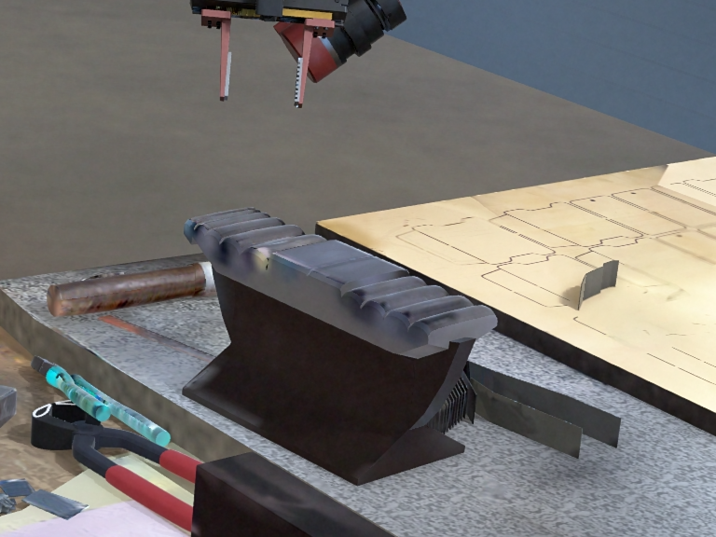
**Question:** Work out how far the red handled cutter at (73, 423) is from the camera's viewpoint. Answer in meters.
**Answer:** Roughly 1.65 m

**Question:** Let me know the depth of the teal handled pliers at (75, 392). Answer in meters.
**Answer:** Roughly 1.66 m

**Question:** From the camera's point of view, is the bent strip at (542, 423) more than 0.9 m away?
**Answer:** Yes

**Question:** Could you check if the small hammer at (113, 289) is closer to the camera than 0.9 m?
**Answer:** No

